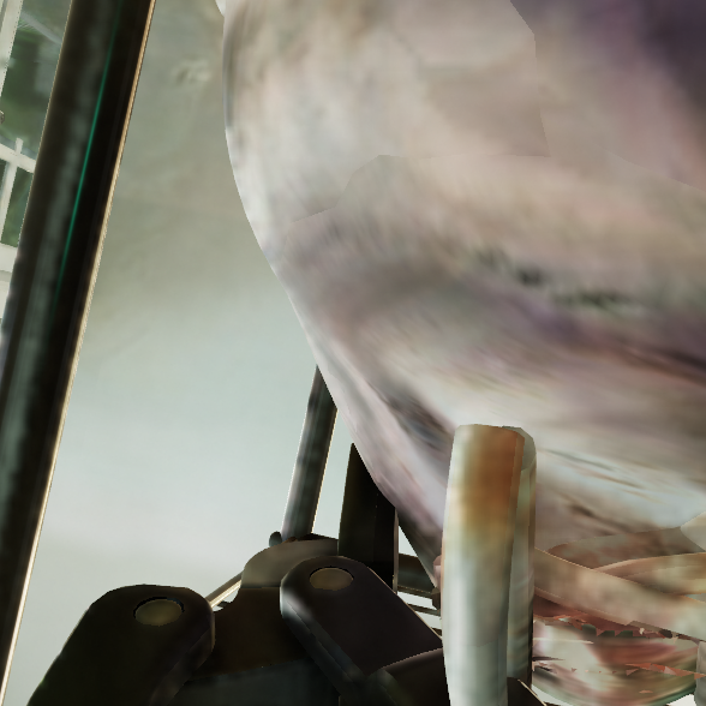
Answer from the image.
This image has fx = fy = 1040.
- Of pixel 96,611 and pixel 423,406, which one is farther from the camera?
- Pixel 96,611 lies farther out.
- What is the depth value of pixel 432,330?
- Depth: 69 mm.
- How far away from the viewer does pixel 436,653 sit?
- Roughly 98 mm from the viewpoint.
